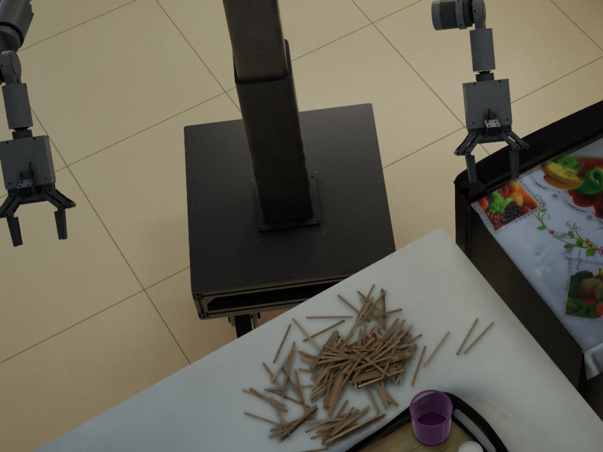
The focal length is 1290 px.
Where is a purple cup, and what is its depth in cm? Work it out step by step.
Pixel: (428, 415)
Opposite edges: (431, 389), (431, 446)
Size in pixels = 446 − 389 = 57 px
True size ≈ 12.6 cm
Distance from the camera = focal length × true size ÷ size in pixels = 1290 × 12.6 ÷ 57 = 285.2 cm
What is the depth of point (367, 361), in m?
2.86
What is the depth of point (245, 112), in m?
3.21
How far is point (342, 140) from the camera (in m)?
3.78
